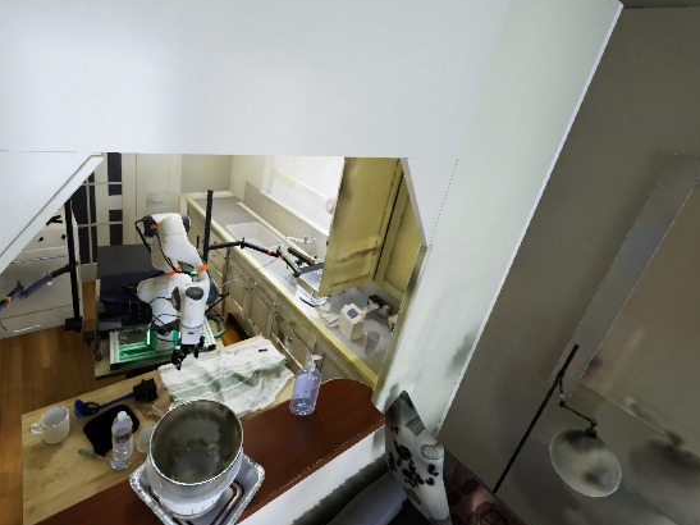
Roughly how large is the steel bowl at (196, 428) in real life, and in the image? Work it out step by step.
Real size ≈ 25.1 cm
Opposite edges: (163, 415), (226, 477)
Size in the image = √((226 - 163)² + (477 - 415)²) = 88 px
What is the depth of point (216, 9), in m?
0.526
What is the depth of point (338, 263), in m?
1.854
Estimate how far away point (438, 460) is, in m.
1.342
